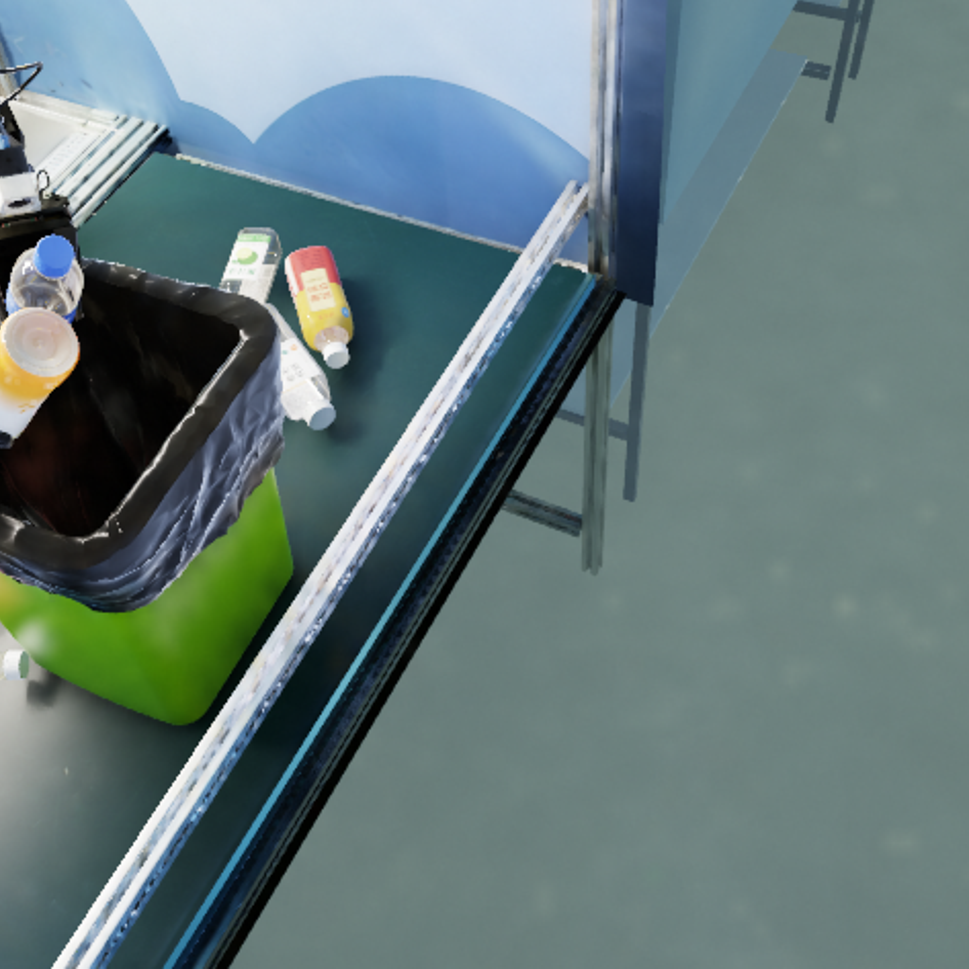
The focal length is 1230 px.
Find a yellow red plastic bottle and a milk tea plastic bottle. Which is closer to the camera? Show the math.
Yellow red plastic bottle: pixel (306, 277), depth ~ 156.4 cm
Milk tea plastic bottle: pixel (31, 361), depth ~ 89.8 cm
Depths: 89.8 < 156.4
Answer: milk tea plastic bottle
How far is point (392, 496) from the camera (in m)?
1.304
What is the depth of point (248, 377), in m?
1.057
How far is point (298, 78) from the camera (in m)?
1.690
